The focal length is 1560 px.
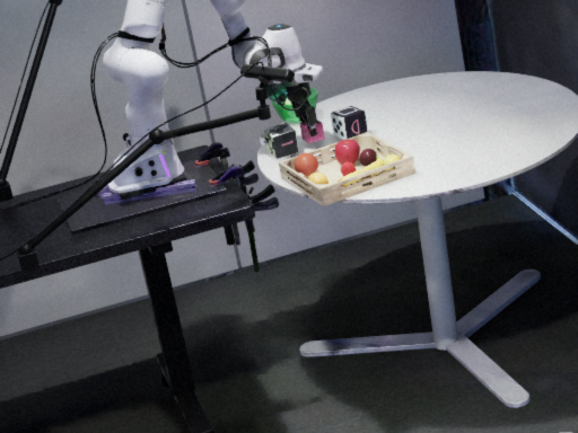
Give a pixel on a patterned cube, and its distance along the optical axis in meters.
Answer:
[282,138], 4.724 meters

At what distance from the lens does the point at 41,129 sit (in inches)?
214.10

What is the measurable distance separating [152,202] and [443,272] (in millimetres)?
992

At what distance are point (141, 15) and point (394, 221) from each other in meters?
1.856

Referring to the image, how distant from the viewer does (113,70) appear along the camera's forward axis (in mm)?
4454

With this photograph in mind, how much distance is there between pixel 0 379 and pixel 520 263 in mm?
1853

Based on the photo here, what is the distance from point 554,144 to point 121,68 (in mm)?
1252

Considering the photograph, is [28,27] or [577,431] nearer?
[577,431]

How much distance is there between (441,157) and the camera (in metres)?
4.534

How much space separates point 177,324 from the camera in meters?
4.720

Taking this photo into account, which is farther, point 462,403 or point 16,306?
point 16,306

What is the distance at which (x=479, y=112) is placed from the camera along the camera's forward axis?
4.812 metres

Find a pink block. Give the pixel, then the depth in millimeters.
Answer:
(318, 135), 4772 millimeters

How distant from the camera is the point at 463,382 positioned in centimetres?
481.2

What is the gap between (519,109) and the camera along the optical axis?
4768 millimetres

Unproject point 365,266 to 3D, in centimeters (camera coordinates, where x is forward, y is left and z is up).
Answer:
(569.0, -27.7, -18.3)

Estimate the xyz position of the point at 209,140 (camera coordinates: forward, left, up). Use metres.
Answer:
(5.626, 0.286, 0.274)

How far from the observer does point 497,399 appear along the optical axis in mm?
4686

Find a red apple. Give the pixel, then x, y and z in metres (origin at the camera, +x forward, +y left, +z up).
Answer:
(346, 148), at (4.548, -0.166, 0.199)

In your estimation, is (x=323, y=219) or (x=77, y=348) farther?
(x=323, y=219)
